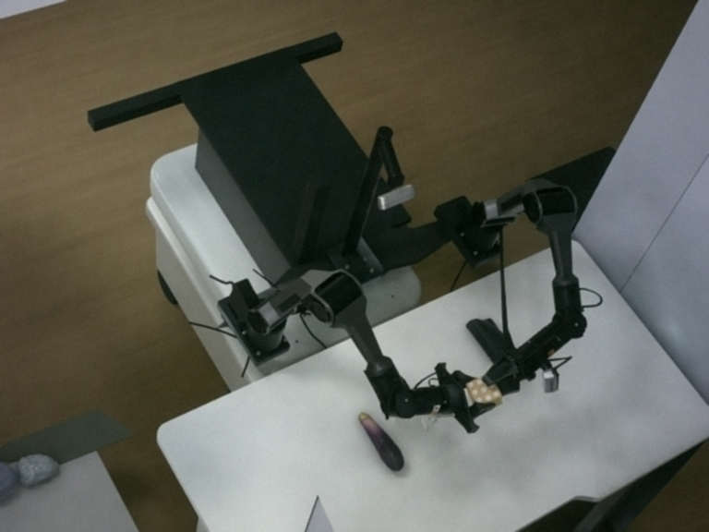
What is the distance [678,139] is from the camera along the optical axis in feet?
8.627

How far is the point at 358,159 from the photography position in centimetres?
307.0

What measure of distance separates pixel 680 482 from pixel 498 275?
1.085 metres

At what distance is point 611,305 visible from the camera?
2.984 metres

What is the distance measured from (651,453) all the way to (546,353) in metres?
0.454

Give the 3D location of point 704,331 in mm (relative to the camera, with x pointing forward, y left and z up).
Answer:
(2782, -815, -151)

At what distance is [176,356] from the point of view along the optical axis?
11.612 ft

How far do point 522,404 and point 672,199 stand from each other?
580 millimetres

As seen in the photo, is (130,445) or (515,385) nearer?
(515,385)

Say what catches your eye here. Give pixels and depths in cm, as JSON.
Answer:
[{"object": "purple eggplant", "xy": [397, 464], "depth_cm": 259.1}]

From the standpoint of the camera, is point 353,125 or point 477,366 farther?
point 353,125

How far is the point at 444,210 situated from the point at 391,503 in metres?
0.766

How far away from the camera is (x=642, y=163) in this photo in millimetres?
2757

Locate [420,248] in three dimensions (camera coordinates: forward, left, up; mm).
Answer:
(2946, -163, 42)

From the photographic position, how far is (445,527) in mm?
2574

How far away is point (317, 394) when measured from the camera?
269.8 centimetres

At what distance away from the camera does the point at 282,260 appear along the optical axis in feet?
9.502

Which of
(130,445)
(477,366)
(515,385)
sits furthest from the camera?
(130,445)
